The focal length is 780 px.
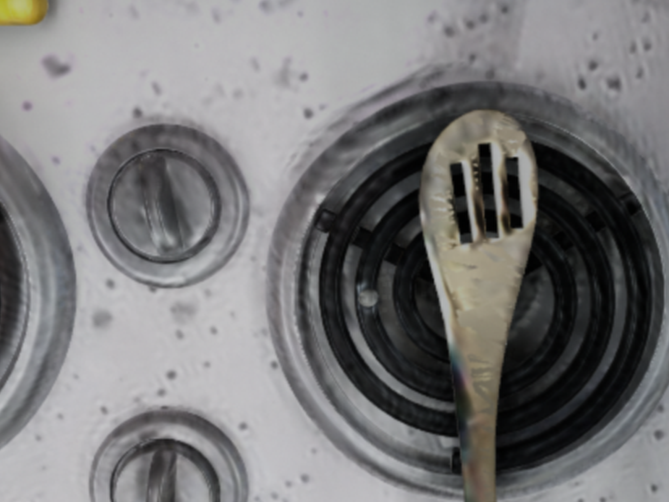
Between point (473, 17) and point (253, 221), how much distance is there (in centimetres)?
9.6

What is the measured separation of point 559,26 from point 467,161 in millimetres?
58

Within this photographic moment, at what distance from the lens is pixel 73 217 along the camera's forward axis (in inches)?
10.35

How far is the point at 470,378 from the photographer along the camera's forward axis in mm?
230

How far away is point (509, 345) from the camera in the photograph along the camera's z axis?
248 mm

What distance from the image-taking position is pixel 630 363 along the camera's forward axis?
0.232m

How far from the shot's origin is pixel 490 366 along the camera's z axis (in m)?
0.230

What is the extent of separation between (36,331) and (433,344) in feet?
0.422

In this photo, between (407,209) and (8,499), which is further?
(8,499)

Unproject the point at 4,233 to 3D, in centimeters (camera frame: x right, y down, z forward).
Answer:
(-10.9, -0.5, 26.0)

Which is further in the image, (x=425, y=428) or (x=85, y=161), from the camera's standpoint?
(x=85, y=161)

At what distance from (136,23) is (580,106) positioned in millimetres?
145

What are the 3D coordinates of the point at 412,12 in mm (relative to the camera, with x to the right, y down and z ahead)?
(25, -76, 249)

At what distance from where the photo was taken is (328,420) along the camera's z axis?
0.250m

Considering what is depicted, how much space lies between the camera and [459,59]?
24.9 centimetres

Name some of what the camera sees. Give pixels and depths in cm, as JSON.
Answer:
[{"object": "stove knob", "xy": [151, 199], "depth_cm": 23.8}, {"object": "wooden slotted spoon", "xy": [475, 318], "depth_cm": 23.1}]

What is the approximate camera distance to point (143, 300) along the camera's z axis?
0.263 m
